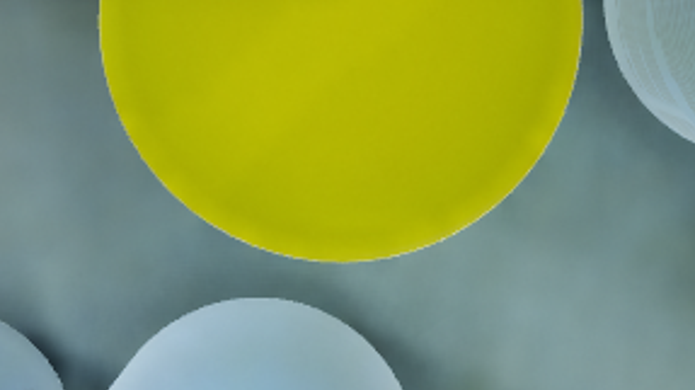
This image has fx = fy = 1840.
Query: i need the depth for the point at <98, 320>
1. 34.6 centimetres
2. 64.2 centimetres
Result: 1
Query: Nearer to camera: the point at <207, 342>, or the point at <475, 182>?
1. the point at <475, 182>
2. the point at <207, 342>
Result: 1
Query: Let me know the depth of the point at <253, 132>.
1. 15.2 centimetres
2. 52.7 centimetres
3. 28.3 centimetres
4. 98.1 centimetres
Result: 1
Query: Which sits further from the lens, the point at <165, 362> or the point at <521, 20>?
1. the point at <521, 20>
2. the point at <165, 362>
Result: 2
